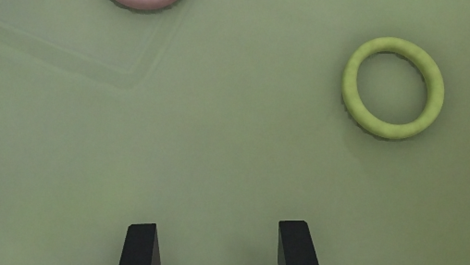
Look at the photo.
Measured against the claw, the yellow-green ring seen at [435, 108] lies right.
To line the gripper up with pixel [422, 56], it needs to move 3.1 inches right.
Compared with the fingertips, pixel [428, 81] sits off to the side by 3.2 inches right.
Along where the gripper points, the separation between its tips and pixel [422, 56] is 3.0 inches.
